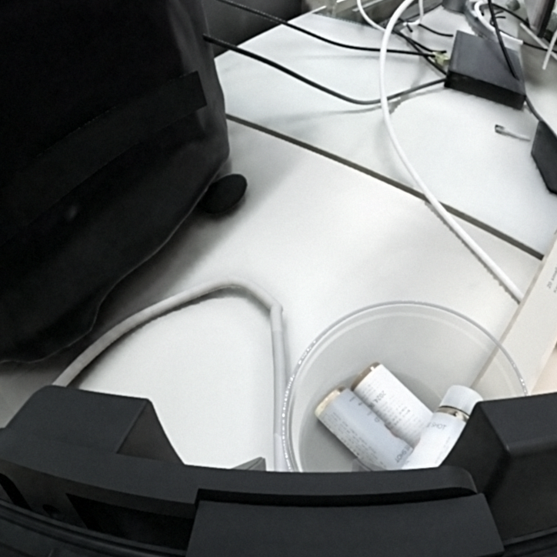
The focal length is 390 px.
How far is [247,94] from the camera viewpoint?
1.373 ft

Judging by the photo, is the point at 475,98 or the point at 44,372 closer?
the point at 44,372

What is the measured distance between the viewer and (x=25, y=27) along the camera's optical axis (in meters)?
0.151

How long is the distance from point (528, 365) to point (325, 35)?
0.547 m

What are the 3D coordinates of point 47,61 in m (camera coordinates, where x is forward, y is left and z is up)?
(0.168, 0.131, 0.118)

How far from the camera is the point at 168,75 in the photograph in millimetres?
231

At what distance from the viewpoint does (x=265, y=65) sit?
1.511ft

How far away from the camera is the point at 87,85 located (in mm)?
191

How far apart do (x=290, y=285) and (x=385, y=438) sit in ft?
0.411

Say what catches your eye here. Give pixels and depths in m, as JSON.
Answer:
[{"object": "small black power adapter", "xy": [551, 155], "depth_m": 0.348}]

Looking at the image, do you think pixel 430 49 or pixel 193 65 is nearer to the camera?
pixel 193 65

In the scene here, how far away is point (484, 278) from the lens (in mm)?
271

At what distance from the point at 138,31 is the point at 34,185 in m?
0.121

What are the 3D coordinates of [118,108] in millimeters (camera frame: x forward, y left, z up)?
(209, 99, 102)

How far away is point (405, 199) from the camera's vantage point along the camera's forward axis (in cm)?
31.8

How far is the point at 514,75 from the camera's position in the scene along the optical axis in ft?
1.357

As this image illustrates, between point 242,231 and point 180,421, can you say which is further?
point 242,231

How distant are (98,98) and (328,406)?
0.220 m
